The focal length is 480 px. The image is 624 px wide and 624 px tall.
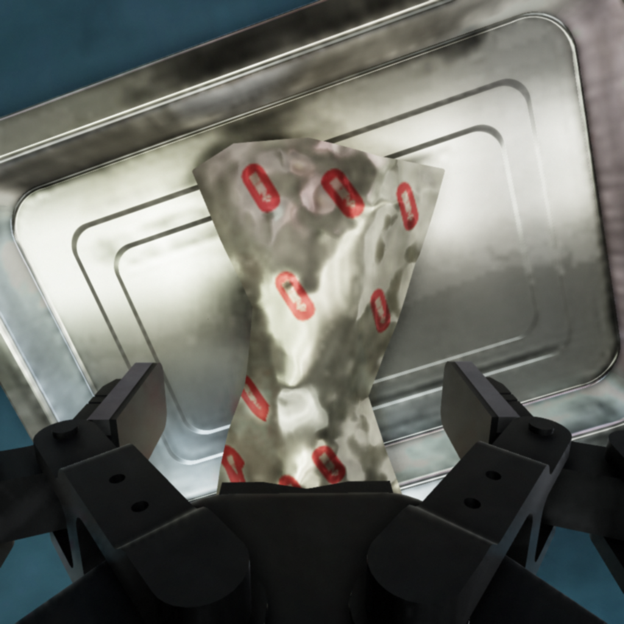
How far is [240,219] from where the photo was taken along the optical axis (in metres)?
0.15

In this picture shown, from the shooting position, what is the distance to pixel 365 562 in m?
0.07

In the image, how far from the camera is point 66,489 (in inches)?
3.20

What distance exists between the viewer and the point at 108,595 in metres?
0.06

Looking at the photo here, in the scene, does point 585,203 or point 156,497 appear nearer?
point 156,497

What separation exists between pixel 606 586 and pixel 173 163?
0.27 meters

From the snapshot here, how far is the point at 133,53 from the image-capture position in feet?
0.54

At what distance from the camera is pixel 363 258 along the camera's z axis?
153 millimetres

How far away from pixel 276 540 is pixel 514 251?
0.485 ft

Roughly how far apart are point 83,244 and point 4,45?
0.07 m

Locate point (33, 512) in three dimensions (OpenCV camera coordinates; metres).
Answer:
(-0.056, 0.040, 0.098)

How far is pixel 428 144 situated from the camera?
171mm

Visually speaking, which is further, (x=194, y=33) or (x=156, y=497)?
(x=194, y=33)

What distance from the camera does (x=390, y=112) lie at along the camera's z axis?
0.17 meters

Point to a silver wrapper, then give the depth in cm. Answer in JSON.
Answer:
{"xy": [332, 293], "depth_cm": 15.0}

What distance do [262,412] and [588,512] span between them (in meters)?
0.10

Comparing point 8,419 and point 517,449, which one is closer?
point 517,449

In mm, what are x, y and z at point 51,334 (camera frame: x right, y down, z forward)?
(-99, 8, 185)
